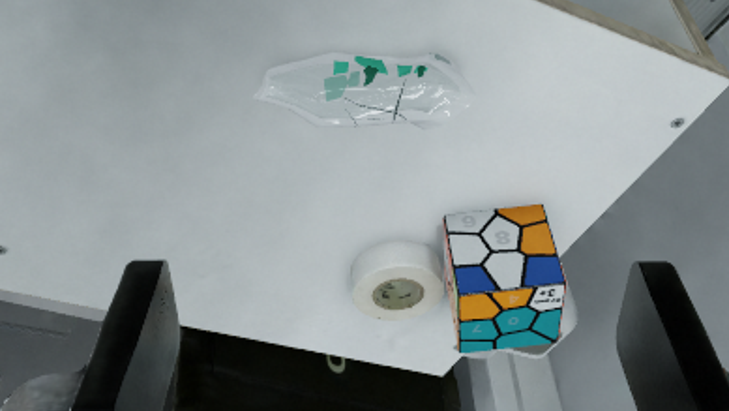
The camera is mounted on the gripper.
what is distance of point [439, 408] to the camera
(a) 318mm
(b) 664mm
(c) 1388mm
(d) 152mm
-> c
Checking: how far is the puzzle cube at [508, 248] from my camera right now?
(a) 456mm
(b) 273mm
(c) 163mm
(d) 764mm
-> a
Depth of point [535, 209] from the viewer?
(a) 473mm
(b) 950mm
-> a
